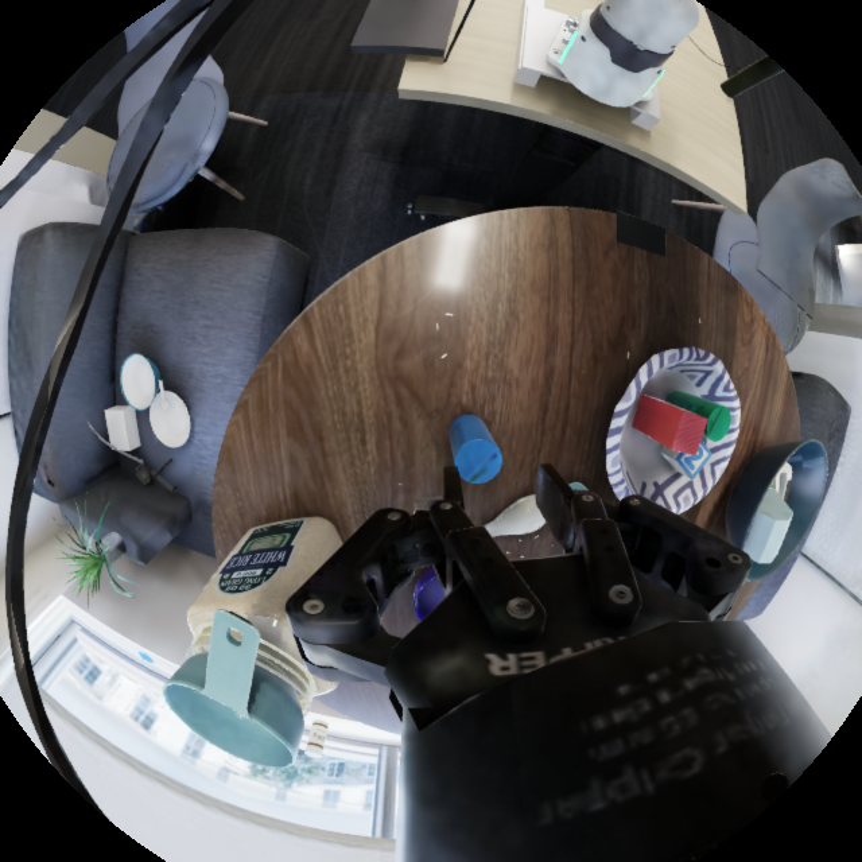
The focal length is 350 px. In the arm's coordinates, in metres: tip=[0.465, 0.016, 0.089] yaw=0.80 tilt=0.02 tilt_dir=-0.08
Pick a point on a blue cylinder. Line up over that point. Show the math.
Blue cylinder: pixel (465, 433)
Where the gripper would land: (484, 454)
Gap right in the picture: about -0.010 m
Gap up in the picture: about 0.009 m
Picture right, in the arm's axes = (cos(yaw), sin(yaw)) = (cos(0.80), sin(0.80)) = (0.697, 0.717)
Picture up, in the arm's axes = (-sin(yaw), cos(yaw)) = (-0.717, 0.697)
Move = gap right * picture right + gap up * picture up = -0.010 * (0.697, 0.717) + 0.009 * (-0.717, 0.697) = (-0.013, -0.001) m
New position = tip + move = (0.465, 0.016) + (-0.013, -0.001) = (0.452, 0.015) m
Length of the move = sqrt((-0.013)^2 + (-0.001)^2) = 0.013 m
Lined up before the move (within 0.02 m)? 0.013 < 0.02, so yes
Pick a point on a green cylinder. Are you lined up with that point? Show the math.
Green cylinder: pixel (697, 404)
Where the gripper would land: (484, 454)
Gap right in the picture: about 0.176 m
Gap up in the picture: about 0.026 m
Picture right, in the arm's axes = (cos(yaw), sin(yaw)) = (cos(0.80), sin(0.80)) = (0.697, 0.717)
Picture up, in the arm's axes = (-sin(yaw), cos(yaw)) = (-0.717, 0.697)
Move = gap right * picture right + gap up * picture up = 0.176 * (0.697, 0.717) + 0.026 * (-0.717, 0.697) = (0.104, 0.144) m
New position = tip + move = (0.465, 0.016) + (0.104, 0.144) = (0.569, 0.160) m
Length of the move = sqrt(0.104^2 + 0.144^2) = 0.178 m
Lined up (within 0.02 m)? 0.178 >= 0.02, so no
